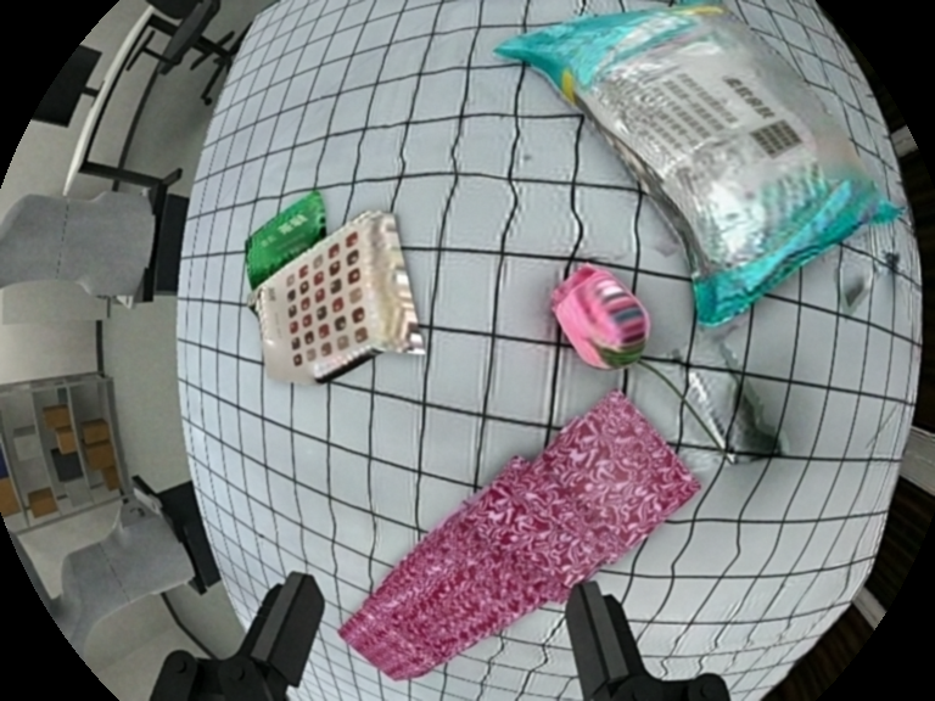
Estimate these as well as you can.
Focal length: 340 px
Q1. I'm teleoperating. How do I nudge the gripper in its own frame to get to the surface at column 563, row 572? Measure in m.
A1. The fingertips will meet the surface at column 563, row 572 after a gripper-frame move of 0.070 meters to the right, 0.084 meters down and 0.066 meters forward.

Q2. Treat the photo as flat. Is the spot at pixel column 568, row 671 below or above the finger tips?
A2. The spot at pixel column 568, row 671 appears below the finger tips in the photo.

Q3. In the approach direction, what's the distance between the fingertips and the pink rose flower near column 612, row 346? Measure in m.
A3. Approx. 0.068 meters.

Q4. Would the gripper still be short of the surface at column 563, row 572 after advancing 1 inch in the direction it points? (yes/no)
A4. yes

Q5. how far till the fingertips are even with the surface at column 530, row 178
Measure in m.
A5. About 0.131 meters along the axis.

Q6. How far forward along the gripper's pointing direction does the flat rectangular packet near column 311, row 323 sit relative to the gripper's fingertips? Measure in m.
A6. Something like 0.154 meters.

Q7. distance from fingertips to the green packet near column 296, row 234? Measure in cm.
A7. Distance is 24.8 centimeters.

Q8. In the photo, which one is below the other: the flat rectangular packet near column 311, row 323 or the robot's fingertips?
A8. The robot's fingertips appear below the flat rectangular packet near column 311, row 323 in the photo.

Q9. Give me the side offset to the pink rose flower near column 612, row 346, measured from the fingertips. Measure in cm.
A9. Roughly 7.4 centimeters to the right for the pink rose flower near column 612, row 346.

